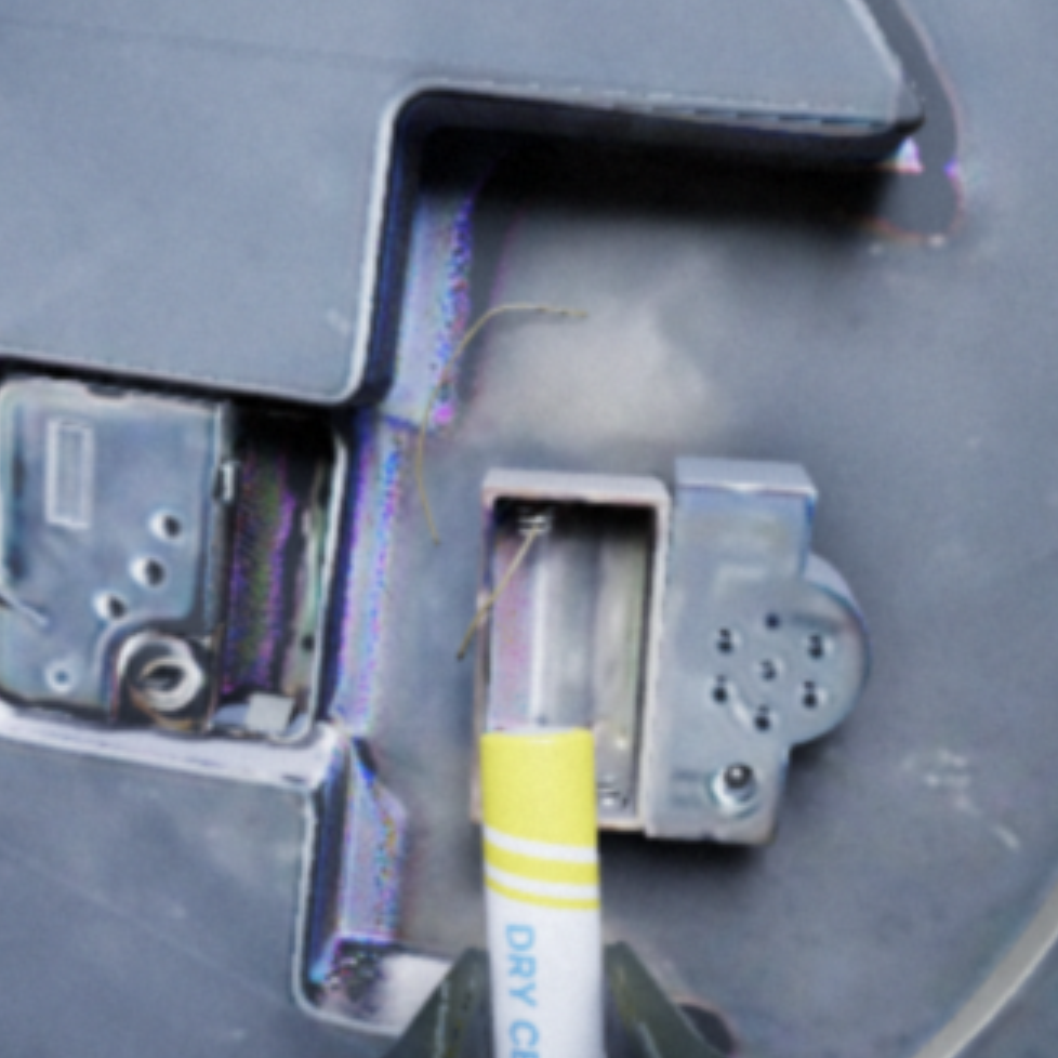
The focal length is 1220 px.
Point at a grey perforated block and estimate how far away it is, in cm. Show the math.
Location: (683, 673)
Endpoints: (468, 632), (872, 661)
Apparent span = √((872 - 468)² + (661 - 632)²) = 405 px
Real span ≈ 6.1 cm
Distance = focal length · real span / apparent span = 1220 · 6.1 / 405 = 18.4 cm
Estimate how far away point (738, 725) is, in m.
0.189
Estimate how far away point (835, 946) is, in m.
0.218
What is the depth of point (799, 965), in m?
0.220
